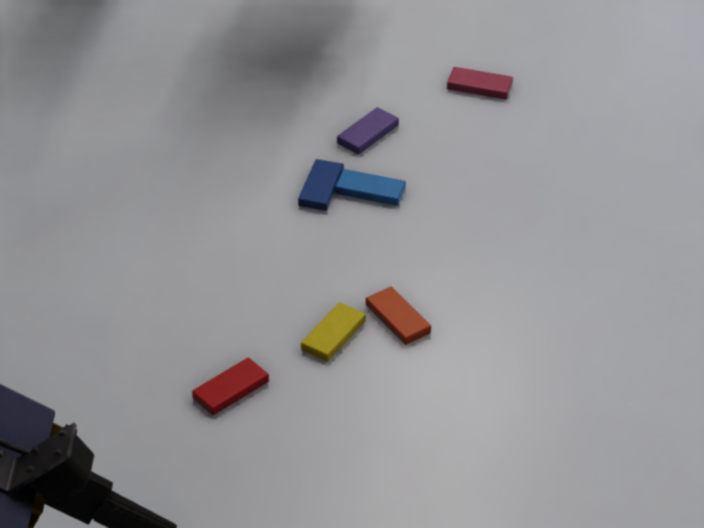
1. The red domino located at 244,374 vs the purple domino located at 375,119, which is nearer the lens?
the red domino
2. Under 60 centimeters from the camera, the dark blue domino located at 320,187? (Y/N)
N
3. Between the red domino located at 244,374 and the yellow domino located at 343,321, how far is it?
about 7 centimeters
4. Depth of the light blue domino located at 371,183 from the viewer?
about 132 centimeters
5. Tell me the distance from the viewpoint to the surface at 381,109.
about 138 centimeters
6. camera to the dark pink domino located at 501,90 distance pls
about 140 centimeters
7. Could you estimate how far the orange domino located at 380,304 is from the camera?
about 124 centimeters
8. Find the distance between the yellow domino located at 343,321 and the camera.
about 123 centimeters
